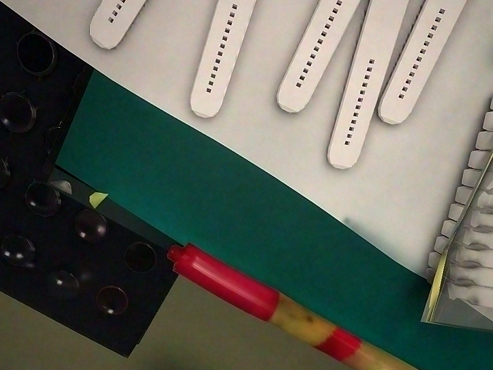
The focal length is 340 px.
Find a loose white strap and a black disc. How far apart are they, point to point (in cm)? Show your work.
Loose white strap: at (370, 43), depth: about 20.6 cm
Black disc: at (13, 105), depth: about 40.3 cm
Difference in the image plane: about 33.2 cm
Depth difference = 40.3 - 20.6 = 19.7 cm
Total distance = sqrt(difference in the image plane^2 + depth difference^2) = sqrt(33.2^2 + 19.7^2) = 38.6 cm
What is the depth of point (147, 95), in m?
0.225
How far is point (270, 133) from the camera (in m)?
0.227
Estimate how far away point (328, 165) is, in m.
0.231
